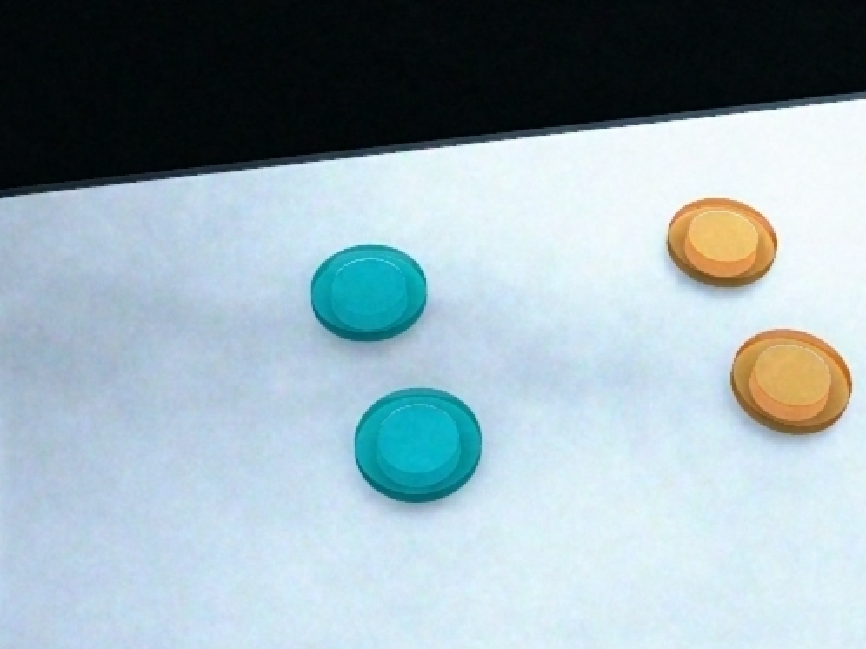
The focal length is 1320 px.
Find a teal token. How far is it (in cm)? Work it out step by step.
Location: (362, 294)
Opposite edges: (311, 292), (426, 292)
Size in pixels = 426 - 311 = 115 px
Real size ≈ 2.8 cm
Distance = focal length * real size / size in pixels = 1320 * 2.8 / 115 = 32.1 cm
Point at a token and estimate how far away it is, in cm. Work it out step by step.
Location: (757, 378)
Opposite edges: (733, 362), (848, 400)
Size in pixels = sqrt((848 - 733)^2 + (400 - 362)^2) = 121 px
Real size ≈ 2.8 cm
Distance = focal length * real size / size in pixels = 1320 * 2.8 / 121 = 30.5 cm
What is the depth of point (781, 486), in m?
0.30
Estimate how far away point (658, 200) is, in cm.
36.1
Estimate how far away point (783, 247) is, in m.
0.35
